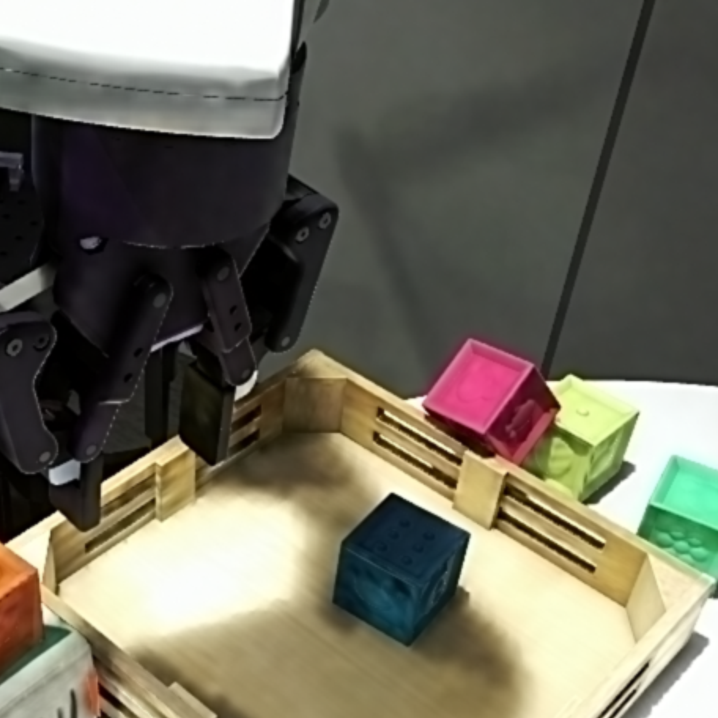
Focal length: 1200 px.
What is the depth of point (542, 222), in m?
1.601
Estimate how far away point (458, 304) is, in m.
1.744
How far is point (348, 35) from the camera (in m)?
1.588
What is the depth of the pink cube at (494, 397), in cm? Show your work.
Real span ≈ 7.4 cm
Edges: (447, 370), (546, 428)
Span in the image = sqrt((546 - 447)^2 + (428 - 370)^2) = 115 px
Depth = focal length * real span / span in the image = 1200 * 7.4 / 115 = 77.2 cm
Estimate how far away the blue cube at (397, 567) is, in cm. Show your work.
Real span ≈ 7.6 cm
Edges: (365, 623), (430, 511)
Span in the image = sqrt((430 - 365)^2 + (623 - 511)^2) = 129 px
Depth = focal length * real span / span in the image = 1200 * 7.6 / 129 = 70.7 cm
